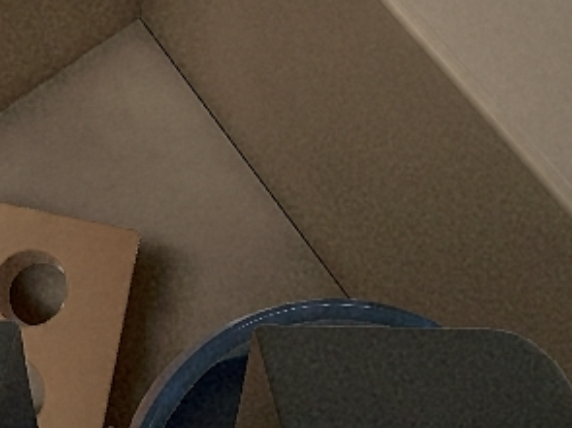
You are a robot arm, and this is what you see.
Tell me the distance from the camera to pixel (189, 239). Give it in metres.
The picture puts pixel (189, 239) at a depth of 0.253 m.
So how far is pixel (171, 155) from pixel (390, 254)? Give it in metres.
The straight-line distance between pixel (171, 155) and pixel (390, 254) is 0.082 m.
What is the distance between the camera and pixel (516, 210)? Give it in metres.
The distance from the camera to pixel (516, 210) is 0.155 m.
What's the distance from my viewpoint to pixel (382, 248)? Give it in metres.
Seen from the camera, pixel (382, 248) lies at a depth of 0.216 m.
What's the length of the vector from pixel (516, 210) to pixel (47, 405)? Give it in metres.
Between pixel (516, 210) and pixel (47, 405), the distance is 0.123 m.
I want to know how far pixel (64, 20) is from pixel (189, 239). Give it in metres.
Measured in 3D, the distance from pixel (64, 20) to pixel (189, 239) is 0.082 m.
